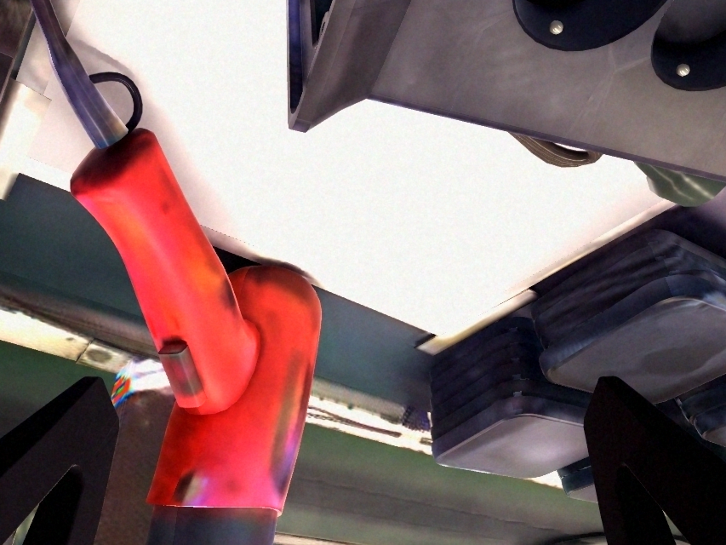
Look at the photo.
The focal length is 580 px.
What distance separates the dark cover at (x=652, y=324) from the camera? 33.7 cm
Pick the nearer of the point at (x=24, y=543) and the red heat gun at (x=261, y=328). the point at (x=24, y=543)
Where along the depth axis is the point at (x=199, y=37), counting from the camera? 25.2 cm
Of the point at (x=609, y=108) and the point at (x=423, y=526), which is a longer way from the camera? the point at (x=423, y=526)
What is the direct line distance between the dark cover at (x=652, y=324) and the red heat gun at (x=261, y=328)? 22.8 cm
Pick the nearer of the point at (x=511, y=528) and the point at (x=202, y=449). the point at (x=202, y=449)
